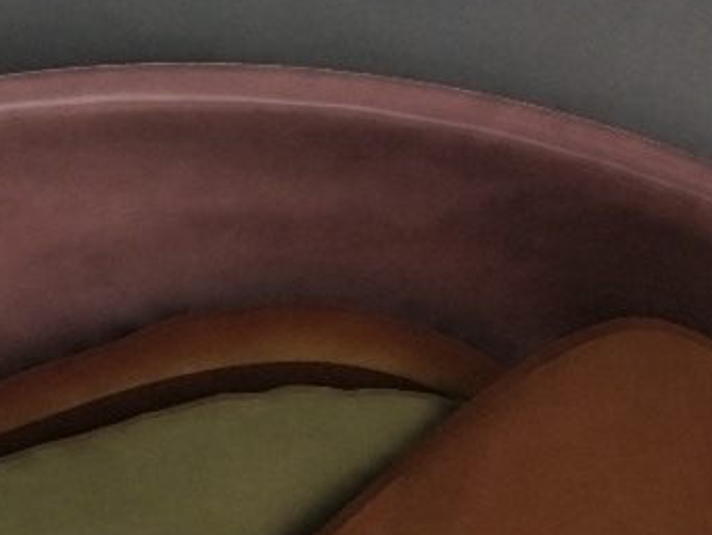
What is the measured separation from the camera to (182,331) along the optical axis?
132 millimetres

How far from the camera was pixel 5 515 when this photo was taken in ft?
0.400

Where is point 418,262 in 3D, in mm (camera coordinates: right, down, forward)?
(6, 0, 137)

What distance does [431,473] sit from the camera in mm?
120

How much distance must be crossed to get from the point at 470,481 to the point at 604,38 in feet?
0.155

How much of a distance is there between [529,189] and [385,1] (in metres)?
0.025

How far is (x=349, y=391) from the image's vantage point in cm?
12.3

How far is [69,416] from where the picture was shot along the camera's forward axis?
0.127 m

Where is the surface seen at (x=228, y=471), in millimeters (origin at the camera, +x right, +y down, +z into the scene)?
(-11, 17, 123)

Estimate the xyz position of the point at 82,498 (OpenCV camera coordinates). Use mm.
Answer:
(-23, 19, 122)

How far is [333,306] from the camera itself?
13.6 cm

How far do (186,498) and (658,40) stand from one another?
0.062 metres

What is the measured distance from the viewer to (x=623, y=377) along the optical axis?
0.118 m

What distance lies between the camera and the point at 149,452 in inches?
4.79

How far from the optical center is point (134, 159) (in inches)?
5.06
